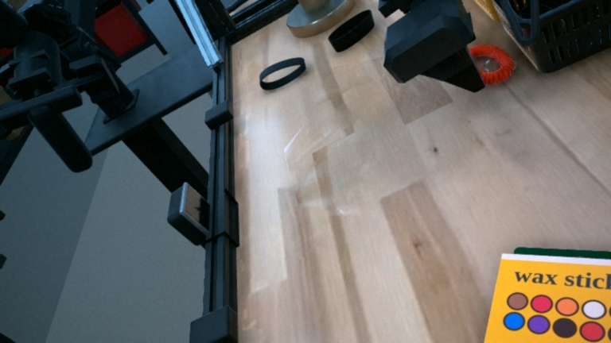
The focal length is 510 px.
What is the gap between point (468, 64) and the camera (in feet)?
1.31

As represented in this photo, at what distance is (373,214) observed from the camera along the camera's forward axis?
0.40 m

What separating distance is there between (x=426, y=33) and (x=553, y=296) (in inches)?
7.23

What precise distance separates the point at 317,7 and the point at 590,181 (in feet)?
1.51

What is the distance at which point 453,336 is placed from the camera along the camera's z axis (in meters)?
0.30

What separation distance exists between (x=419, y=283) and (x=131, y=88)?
0.74 meters

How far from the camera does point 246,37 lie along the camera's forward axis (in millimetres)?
807

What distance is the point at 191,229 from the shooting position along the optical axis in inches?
17.49

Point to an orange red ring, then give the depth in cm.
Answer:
(475, 51), 47.0 cm

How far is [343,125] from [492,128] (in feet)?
0.49

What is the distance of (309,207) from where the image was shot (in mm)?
441

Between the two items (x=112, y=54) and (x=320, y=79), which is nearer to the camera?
(x=320, y=79)

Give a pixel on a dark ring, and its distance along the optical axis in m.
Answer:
(340, 35), 0.627 m

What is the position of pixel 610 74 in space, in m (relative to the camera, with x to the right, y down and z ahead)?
(0.228, -0.073, 0.382)

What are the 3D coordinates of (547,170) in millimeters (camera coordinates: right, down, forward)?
(165, -1, 348)

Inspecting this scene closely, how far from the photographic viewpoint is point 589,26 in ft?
1.25

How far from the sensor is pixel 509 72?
1.406 feet

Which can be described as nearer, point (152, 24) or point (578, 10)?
point (578, 10)

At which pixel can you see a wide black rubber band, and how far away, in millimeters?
(276, 84), 633 millimeters

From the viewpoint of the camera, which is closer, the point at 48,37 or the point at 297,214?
the point at 297,214
